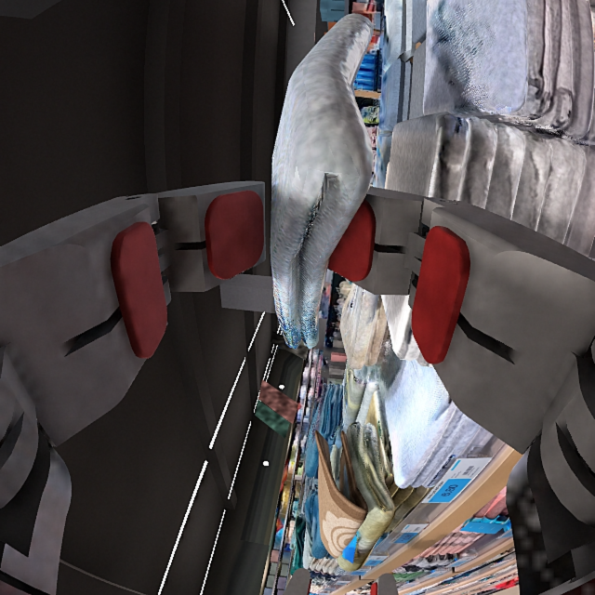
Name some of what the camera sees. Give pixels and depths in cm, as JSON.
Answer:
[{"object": "tan towel", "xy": [334, 505], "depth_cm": 28.7}]

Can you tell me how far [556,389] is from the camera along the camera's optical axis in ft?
0.122

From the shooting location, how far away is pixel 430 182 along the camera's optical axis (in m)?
0.150

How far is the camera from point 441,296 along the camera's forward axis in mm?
61

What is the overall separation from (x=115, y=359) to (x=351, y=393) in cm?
46.4

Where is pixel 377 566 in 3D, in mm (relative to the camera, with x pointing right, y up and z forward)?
(156, -521, 413)

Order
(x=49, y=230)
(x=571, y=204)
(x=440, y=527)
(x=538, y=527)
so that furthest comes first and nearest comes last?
1. (x=440, y=527)
2. (x=571, y=204)
3. (x=49, y=230)
4. (x=538, y=527)

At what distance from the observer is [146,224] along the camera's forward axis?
64mm

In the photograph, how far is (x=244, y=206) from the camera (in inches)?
4.24

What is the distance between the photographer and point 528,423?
43 millimetres

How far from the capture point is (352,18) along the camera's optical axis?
0.121 metres

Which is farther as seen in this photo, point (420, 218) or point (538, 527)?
point (420, 218)

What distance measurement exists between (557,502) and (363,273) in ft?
0.288

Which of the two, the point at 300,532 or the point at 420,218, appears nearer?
the point at 420,218

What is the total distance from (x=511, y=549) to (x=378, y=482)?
2.400ft

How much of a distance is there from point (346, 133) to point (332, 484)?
1.091 feet

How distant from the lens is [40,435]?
0.121ft

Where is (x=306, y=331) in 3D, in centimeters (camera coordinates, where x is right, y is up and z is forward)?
(0.5, -1.9, 17.2)
